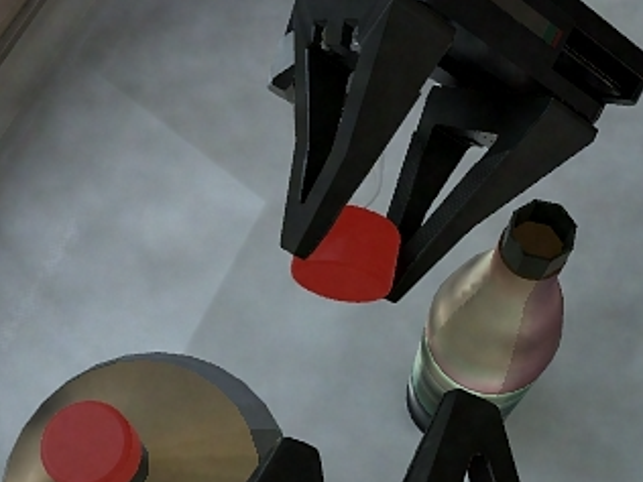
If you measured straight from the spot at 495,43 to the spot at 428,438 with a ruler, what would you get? 11.1 cm
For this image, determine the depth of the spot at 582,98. 25.8 cm
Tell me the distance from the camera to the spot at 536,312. 37.4 cm
